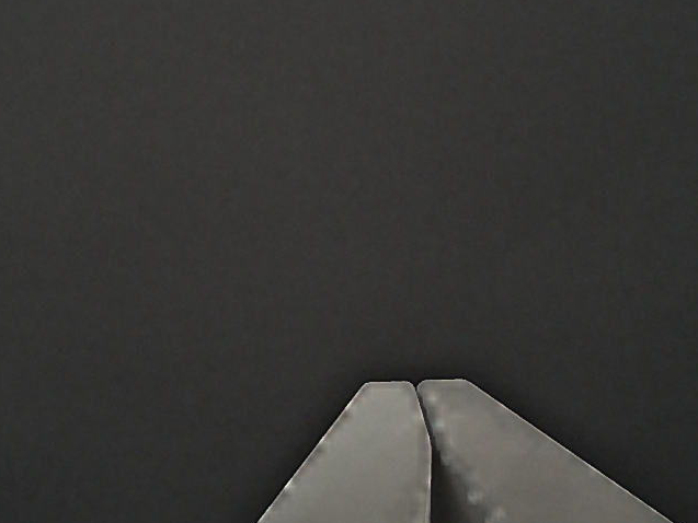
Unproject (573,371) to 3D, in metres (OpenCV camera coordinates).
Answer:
(0.019, 0.009, 0.115)

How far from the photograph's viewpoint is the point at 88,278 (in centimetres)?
11.3

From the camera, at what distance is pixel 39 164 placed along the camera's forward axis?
0.369 ft

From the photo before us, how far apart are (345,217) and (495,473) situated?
0.109 feet

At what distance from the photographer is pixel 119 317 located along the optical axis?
0.371 ft

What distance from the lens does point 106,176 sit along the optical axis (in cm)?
11.3

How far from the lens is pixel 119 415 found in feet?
0.371

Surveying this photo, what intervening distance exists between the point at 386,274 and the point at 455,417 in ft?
0.064

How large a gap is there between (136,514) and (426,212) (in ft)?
0.117

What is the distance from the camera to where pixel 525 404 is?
0.376 feet

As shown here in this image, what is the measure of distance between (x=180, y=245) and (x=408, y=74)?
0.080 feet

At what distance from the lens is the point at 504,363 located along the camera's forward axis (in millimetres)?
114

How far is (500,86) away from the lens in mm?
114

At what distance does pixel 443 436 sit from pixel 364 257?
24mm

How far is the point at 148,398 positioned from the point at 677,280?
0.152 ft

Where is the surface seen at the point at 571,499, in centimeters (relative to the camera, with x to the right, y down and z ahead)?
(1.4, 1.5, 8.3)

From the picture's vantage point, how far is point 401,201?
11.4cm

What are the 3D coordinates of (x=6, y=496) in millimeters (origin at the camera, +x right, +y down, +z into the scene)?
(-29, 20, 113)
